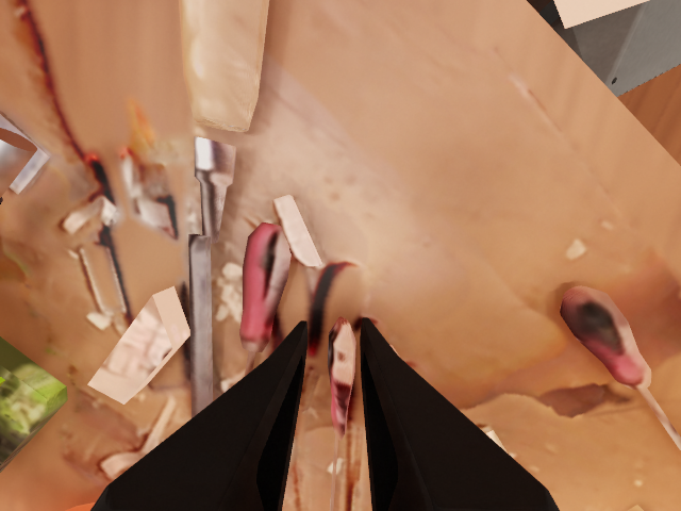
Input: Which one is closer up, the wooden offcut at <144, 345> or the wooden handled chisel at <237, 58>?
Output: wooden handled chisel
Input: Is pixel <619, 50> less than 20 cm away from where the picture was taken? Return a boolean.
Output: False
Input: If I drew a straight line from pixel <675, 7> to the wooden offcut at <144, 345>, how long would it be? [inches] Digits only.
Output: 33.2
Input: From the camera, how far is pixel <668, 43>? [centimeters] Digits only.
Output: 43.3
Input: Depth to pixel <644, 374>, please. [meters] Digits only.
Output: 0.109
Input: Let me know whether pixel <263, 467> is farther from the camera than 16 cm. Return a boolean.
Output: False
